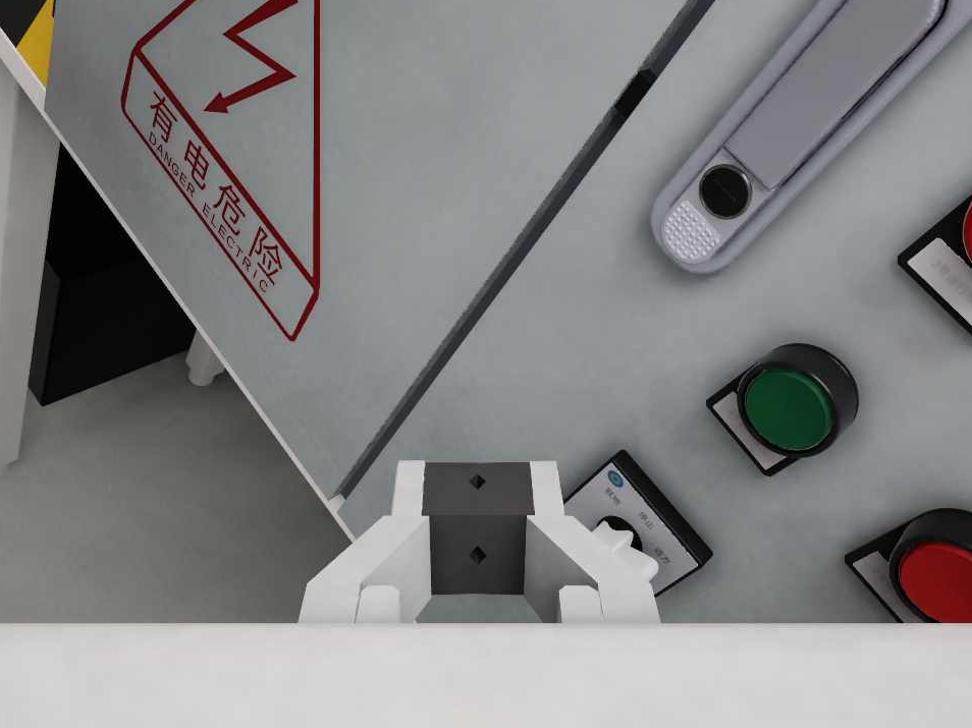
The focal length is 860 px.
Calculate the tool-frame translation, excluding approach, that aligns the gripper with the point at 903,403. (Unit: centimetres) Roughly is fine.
Right by 12cm / down by 3cm.
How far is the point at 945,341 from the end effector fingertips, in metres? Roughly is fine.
About 0.15m.
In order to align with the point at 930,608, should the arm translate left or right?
Right.
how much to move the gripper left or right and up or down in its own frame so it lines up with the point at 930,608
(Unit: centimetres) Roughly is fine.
Right by 13cm / down by 8cm.
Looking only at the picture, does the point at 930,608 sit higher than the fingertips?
No.
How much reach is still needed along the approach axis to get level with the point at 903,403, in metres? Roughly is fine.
About 0.08m.
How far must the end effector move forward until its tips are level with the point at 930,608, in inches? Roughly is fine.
About 2in.
